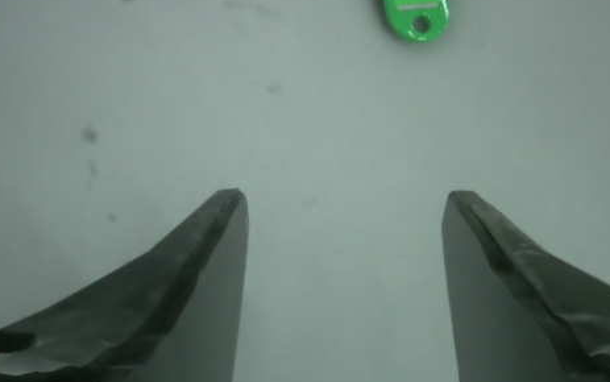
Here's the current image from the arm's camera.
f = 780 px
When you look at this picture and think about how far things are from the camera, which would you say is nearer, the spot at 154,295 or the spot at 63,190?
The spot at 154,295.
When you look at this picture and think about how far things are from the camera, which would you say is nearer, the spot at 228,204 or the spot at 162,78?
The spot at 228,204.
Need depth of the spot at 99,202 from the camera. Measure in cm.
Approximately 23.2 cm.
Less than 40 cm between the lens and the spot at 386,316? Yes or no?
Yes.
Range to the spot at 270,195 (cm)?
Approximately 23.8 cm.
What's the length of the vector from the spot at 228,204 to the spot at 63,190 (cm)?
Approximately 11.6 cm.
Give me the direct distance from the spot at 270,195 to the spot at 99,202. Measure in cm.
Approximately 5.1 cm.
